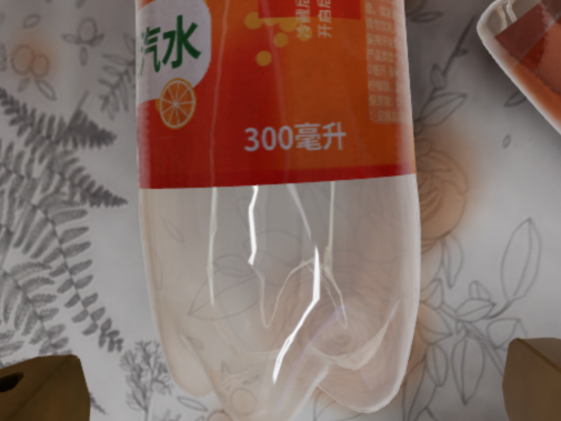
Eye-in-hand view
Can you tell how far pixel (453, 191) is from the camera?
Around 144 mm.
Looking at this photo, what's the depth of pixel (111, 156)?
That's 167 mm.
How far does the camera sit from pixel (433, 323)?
Somewhere near 151 mm.
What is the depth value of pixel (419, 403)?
Depth: 155 mm.
